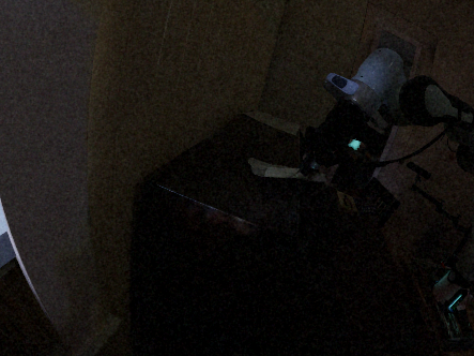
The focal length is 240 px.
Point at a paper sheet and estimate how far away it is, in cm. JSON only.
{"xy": [293, 132], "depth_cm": 100.0}
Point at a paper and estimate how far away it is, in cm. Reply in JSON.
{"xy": [293, 174], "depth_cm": 47.9}
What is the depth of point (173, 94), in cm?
44.8
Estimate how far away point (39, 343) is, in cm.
30.5
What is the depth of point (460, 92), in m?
1.05
